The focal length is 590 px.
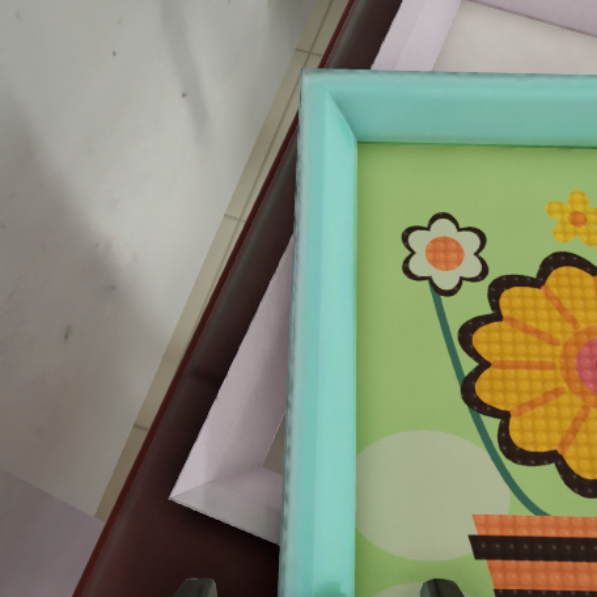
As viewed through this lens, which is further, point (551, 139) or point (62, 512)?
point (62, 512)

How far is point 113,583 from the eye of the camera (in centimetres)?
12.6

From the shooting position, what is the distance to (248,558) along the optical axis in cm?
12.7

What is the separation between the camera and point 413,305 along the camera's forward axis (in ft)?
0.432

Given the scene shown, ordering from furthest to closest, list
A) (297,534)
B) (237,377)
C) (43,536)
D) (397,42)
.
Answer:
1. (43,536)
2. (397,42)
3. (237,377)
4. (297,534)

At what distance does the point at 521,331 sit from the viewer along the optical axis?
12.8 cm

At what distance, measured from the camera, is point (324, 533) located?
0.342 ft

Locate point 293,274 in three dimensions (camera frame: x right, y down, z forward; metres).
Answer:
(-0.001, -0.005, 0.125)

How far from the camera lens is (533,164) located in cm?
14.7

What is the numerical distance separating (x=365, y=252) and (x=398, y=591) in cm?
7.4

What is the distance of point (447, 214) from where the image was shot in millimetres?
141

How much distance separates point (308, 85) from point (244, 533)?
0.106 metres

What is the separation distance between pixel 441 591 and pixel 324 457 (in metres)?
0.033

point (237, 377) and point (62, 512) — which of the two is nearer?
point (237, 377)

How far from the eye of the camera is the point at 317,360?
4.61 inches

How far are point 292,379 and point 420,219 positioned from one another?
0.172 ft

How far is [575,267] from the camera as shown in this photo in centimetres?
13.4

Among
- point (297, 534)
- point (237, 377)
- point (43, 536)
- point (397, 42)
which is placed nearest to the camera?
point (297, 534)

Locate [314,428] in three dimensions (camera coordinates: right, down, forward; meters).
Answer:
(0.003, 0.025, 0.111)

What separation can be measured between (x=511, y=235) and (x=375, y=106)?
45 mm

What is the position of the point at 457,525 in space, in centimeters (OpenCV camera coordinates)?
(3.2, 4.5, 11.1)

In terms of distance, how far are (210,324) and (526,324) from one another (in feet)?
0.253
